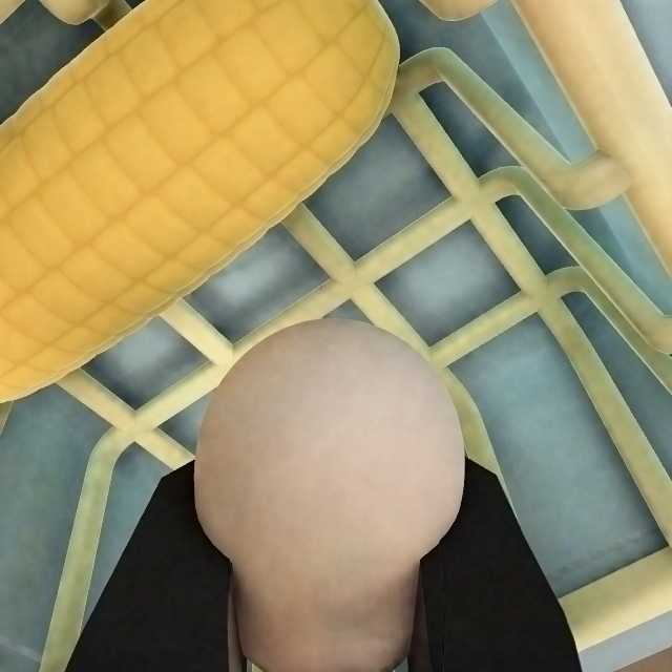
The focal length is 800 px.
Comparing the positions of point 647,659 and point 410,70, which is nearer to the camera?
point 410,70

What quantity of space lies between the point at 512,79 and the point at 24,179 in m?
0.078

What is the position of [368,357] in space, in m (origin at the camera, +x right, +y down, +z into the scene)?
(0.004, 0.002, 0.087)

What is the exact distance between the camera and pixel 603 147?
7.7 centimetres

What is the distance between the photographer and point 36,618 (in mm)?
138

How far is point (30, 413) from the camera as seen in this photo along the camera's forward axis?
0.161 metres

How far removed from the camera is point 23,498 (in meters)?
0.149

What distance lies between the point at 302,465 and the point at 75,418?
0.323 feet

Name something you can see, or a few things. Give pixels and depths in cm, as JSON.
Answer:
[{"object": "yellow dish rack", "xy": [592, 66], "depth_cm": 7.0}]

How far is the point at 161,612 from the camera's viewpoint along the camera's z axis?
3.38 inches

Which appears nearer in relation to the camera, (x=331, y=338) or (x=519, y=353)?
(x=331, y=338)

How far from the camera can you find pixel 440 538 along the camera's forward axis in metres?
0.093

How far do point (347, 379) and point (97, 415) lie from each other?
9.8 cm

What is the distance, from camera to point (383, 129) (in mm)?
136

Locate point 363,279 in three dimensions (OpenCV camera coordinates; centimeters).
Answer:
(0.5, -1.0, 14.4)

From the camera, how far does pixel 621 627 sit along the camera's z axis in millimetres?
126

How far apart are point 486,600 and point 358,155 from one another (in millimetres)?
80

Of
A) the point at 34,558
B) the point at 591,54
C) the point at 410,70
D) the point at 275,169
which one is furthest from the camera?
the point at 34,558
